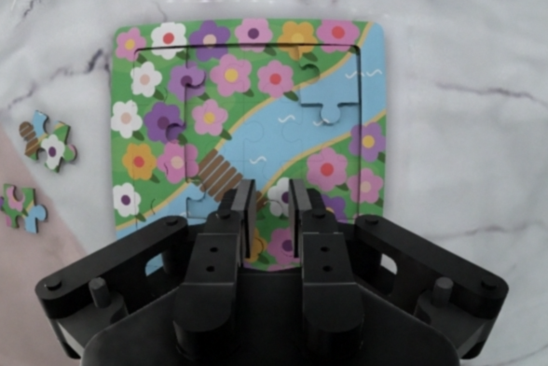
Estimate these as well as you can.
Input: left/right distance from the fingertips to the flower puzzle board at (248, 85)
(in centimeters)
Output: 1.3 cm left, more or less.
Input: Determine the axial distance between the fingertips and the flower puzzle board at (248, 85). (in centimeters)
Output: Still 2.8 cm.
